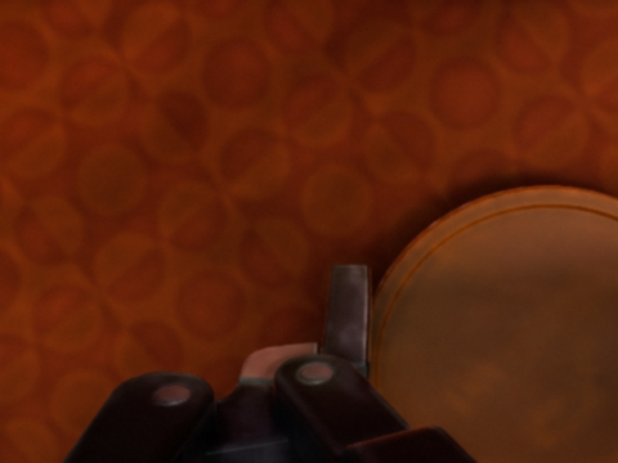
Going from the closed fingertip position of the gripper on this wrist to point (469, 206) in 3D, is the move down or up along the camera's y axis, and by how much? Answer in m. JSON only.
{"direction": "up", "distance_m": 0.018}

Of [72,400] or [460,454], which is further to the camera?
[72,400]

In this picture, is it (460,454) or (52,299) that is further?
(52,299)

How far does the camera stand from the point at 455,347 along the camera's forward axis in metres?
0.166

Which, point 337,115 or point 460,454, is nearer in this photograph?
point 460,454

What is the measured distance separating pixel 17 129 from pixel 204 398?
82 mm

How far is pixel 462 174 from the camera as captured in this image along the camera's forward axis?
0.172m

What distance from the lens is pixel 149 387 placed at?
0.121 meters

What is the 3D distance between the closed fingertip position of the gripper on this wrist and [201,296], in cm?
6.3

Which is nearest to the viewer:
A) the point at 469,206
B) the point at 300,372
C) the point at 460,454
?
the point at 460,454

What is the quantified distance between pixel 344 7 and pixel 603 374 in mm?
81

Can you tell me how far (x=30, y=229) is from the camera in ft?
0.579

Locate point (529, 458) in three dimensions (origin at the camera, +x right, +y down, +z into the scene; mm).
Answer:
(40, 41, 168)

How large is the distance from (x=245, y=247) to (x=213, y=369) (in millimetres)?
24

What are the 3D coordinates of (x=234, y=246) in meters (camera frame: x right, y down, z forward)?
(-0.014, 0.003, 0.176)

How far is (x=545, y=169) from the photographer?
0.170 metres

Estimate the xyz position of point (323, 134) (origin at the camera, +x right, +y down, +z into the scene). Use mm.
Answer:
(3, -18, 174)

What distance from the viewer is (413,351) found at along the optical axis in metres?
0.166

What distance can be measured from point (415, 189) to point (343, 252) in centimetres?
1.8

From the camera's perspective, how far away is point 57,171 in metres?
0.176

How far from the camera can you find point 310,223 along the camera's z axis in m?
0.175

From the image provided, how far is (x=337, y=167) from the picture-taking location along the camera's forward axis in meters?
0.174

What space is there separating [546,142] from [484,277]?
28 millimetres

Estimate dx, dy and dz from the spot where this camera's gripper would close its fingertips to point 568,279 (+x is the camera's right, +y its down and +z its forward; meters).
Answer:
(0.003, -0.006, -0.009)

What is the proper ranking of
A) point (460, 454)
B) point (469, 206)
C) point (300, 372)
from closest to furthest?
point (460, 454) < point (300, 372) < point (469, 206)

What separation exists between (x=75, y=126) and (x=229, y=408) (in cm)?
7.5
